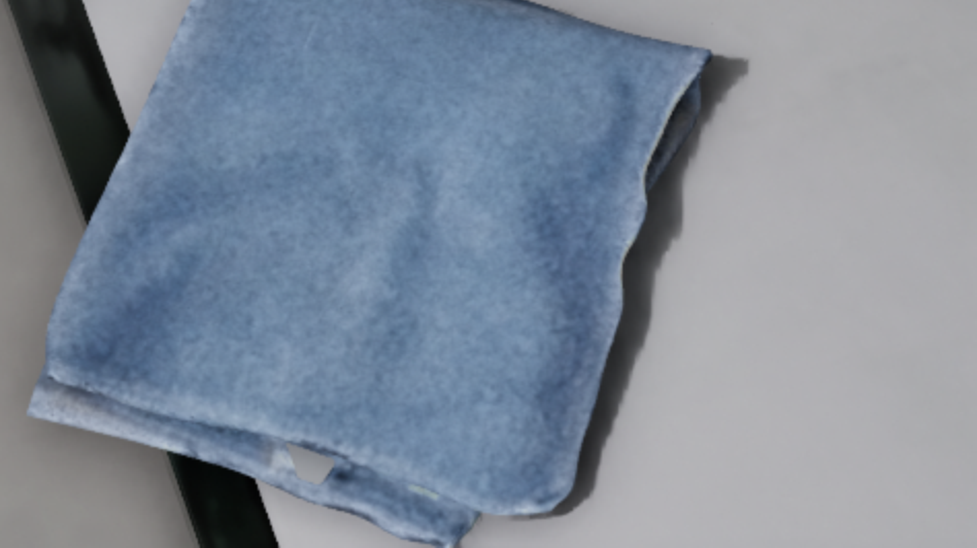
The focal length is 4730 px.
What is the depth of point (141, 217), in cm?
129.4
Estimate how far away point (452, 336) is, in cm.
127.3
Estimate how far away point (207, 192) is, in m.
1.30
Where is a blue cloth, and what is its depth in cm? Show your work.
Location: (252, 233)
Opposite edges: (124, 151), (620, 315)
Size in pixels = sqrt((620 - 124)**2 + (315 - 151)**2) = 522 px
True size ~ 14.5 cm
Distance = focal length * true size / size in pixels = 4730 * 14.5 / 522 = 131.4 cm
